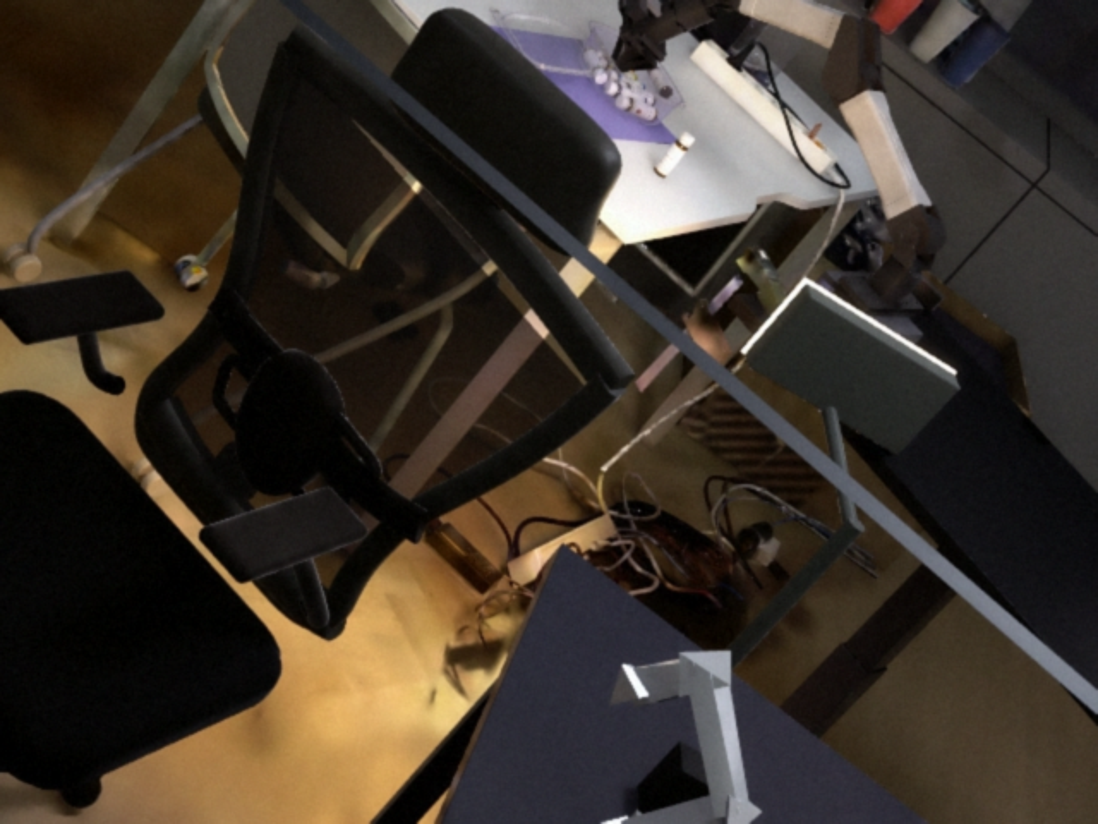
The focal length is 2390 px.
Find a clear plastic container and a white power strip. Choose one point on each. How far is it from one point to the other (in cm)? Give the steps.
Clear plastic container: pixel (579, 55), depth ≈ 379.8 cm
White power strip: pixel (709, 59), depth ≈ 429.2 cm
Difference in the image plane ≈ 25.0 cm
Depth difference = 429.2 - 379.8 = 49.4 cm
Straight-line distance = sqrt(difference in the image plane^2 + depth difference^2) = sqrt(25.0^2 + 49.4^2) = 55.4 cm
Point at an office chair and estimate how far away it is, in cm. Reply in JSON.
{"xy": [398, 376], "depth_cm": 260.7}
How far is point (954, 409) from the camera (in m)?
3.674
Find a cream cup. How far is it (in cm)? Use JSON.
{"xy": [942, 35], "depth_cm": 510.0}
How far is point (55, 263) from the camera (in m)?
3.936
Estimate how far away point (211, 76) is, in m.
3.652
